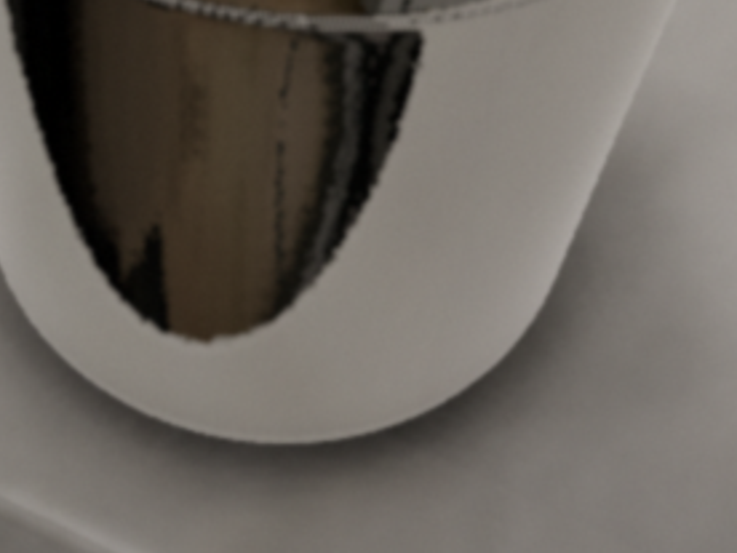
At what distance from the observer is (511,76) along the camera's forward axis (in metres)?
0.134

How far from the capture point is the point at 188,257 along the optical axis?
15.1cm

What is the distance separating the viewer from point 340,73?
0.420ft

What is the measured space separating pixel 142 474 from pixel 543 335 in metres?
0.042

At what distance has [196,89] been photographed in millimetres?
131

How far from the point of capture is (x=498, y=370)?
0.191 metres

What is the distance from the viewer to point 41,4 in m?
0.131

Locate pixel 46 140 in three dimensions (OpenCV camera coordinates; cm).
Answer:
(-2.4, -1.0, 14.7)

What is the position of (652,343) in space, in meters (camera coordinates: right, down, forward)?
(0.028, 0.007, 0.195)

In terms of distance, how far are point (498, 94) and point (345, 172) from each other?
0.040 ft

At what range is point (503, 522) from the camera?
18.2 cm

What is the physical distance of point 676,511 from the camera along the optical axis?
185 millimetres

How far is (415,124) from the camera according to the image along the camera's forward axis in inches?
5.32

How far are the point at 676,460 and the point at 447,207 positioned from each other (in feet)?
0.171

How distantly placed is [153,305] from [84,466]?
2.8cm

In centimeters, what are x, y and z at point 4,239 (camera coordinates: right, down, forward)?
(-3.3, -0.3, 17.3)
